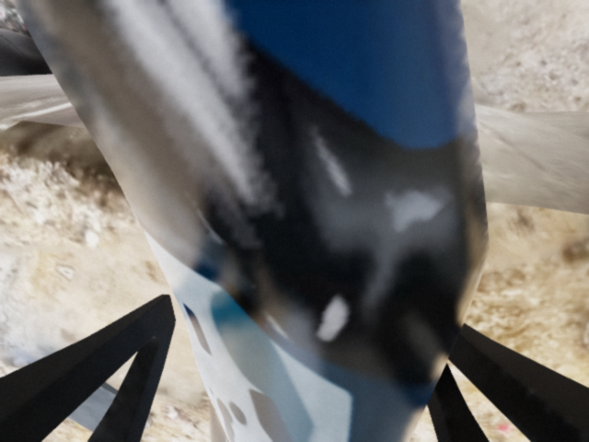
What is the true 3D distance from point (271, 370) to point (213, 380) (m)? A rough figure will do. -> Around 0.04 m, point to point.
What is the true 3D distance from point (144, 337) to point (155, 238) (m)? A rough figure will do. -> Around 0.04 m, point to point.
What is the true 3D distance from point (293, 393) to point (235, 87) (m)? A rough figure will do. -> Around 0.07 m, point to point.
What's the distance from my viewpoint to point (213, 380) (m)? A rough figure will do. -> Maybe 0.10 m.
camera to point (155, 238) distance pls
Measure in m. A rough figure will do. -> About 0.07 m.
Depth order question: does point (144, 337) come after point (271, 370) going away from the camera? Answer yes or no. -> Yes.
Find which of point (235, 87) and point (293, 393) lies farther from the camera. -> Point (293, 393), by depth.
Can you tell how far point (479, 379) is from the camera (m)? A rough figure will do. -> I'd estimate 0.07 m.
